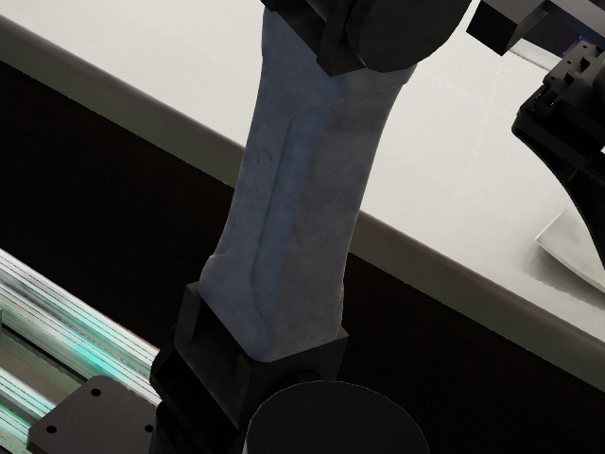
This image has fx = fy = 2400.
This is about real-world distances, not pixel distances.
straight-line distance the spot at pixel column 123, row 71 to the spot at pixel column 561, row 301 = 32 cm
3D dist the spot at pixel column 89, row 221 to the spot at pixel column 285, row 89 = 50 cm
the spot at pixel column 335, row 209 z distance from camera = 119 cm
